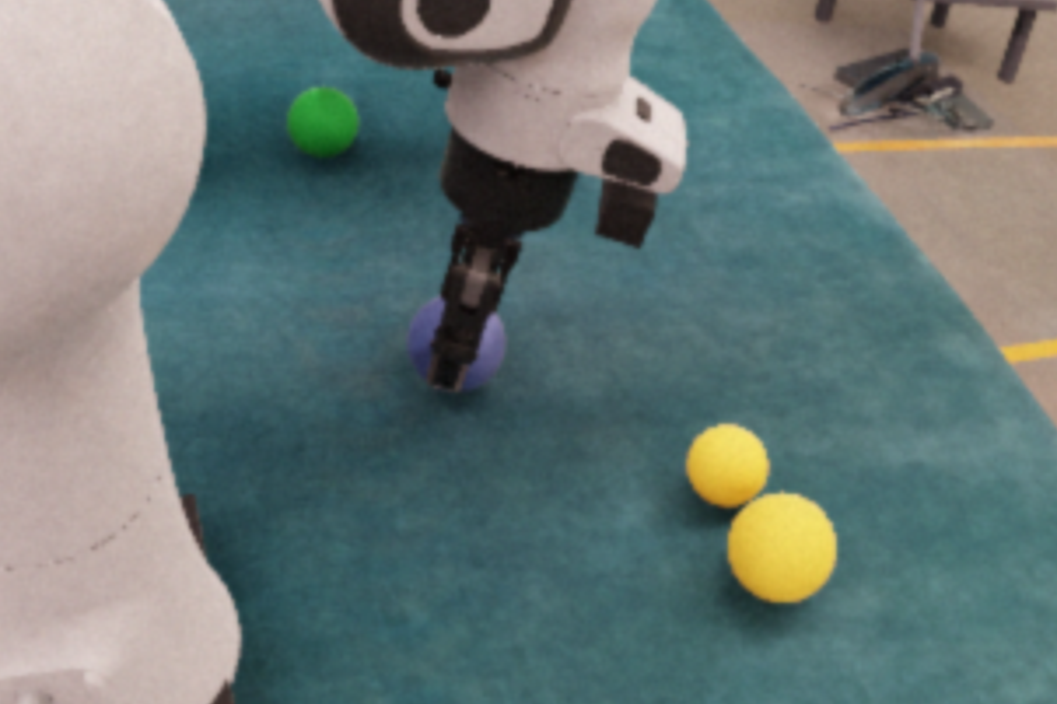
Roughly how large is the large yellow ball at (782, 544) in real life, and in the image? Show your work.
Physical span: about 6.0 cm
Edges: (782, 493), (782, 602)
Span in pixels = 602 - 493 = 109 px
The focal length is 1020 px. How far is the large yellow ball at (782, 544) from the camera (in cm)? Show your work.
Depth = focal length * physical span / span in pixels = 1020 * 6.0 / 109 = 56.1 cm
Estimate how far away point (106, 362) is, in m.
0.31
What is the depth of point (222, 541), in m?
0.56
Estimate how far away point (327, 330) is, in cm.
70.3
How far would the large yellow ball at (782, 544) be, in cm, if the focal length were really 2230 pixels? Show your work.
Depth = focal length * physical span / span in pixels = 2230 * 6.0 / 109 = 122.8 cm
